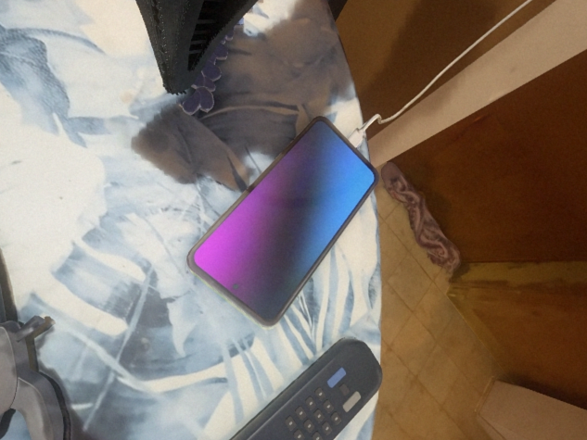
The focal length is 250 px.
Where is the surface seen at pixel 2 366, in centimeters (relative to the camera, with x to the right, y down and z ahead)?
(-14.2, 7.2, 11.5)

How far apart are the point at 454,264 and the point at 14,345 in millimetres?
1498

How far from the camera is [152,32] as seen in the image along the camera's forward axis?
11.8cm

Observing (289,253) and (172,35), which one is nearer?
(172,35)

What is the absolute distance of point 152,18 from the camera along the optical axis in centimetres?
11.2

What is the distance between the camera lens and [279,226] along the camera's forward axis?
0.598 ft

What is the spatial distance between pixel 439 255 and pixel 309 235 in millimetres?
1289

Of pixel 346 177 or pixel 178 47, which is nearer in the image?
pixel 178 47

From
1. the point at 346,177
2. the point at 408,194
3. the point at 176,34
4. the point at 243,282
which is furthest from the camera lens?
the point at 408,194

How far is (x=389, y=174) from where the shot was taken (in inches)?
48.09

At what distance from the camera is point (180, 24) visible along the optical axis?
0.108 metres

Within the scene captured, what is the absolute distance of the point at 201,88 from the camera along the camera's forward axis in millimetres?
188

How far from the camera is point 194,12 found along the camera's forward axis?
106 mm

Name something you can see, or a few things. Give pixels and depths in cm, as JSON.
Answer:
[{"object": "twisted purple-pink cloth", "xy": [436, 247], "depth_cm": 124.3}, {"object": "smartphone", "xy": [264, 230], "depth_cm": 17.8}, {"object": "black remote control", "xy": [302, 438], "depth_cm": 15.1}, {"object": "dark handled pliers", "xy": [0, 358], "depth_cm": 11.5}]

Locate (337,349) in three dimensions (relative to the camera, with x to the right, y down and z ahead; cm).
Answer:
(3.2, 9.5, 17.7)

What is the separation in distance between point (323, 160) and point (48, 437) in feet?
0.760

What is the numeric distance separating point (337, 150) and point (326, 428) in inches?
7.93

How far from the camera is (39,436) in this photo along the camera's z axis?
0.377 ft
